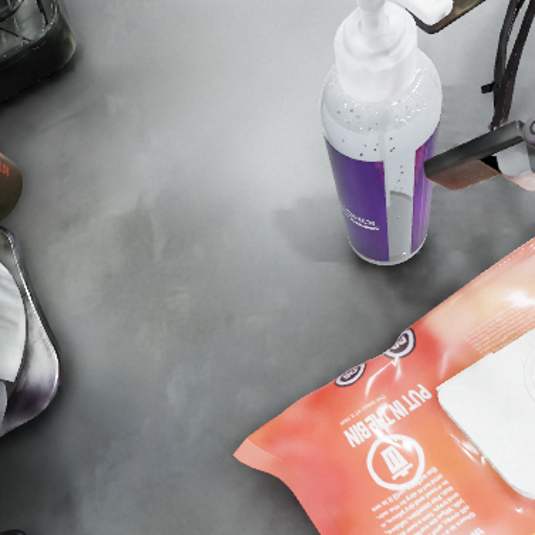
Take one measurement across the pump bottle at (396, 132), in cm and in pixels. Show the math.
Physical span ≈ 4.5 cm
Endpoints: (323, 132), (438, 132)
Span in pixels = 438 − 323 = 115 px
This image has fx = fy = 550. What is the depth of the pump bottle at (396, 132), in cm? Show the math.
Distance = focal length × physical span ÷ span in pixels = 550 × 4.5 ÷ 115 = 21.5 cm
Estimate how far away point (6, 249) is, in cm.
41.6
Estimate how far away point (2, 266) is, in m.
0.40
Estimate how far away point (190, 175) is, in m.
0.40
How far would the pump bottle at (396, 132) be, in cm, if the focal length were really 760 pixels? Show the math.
Distance = focal length × physical span ÷ span in pixels = 760 × 4.5 ÷ 115 = 29.7 cm
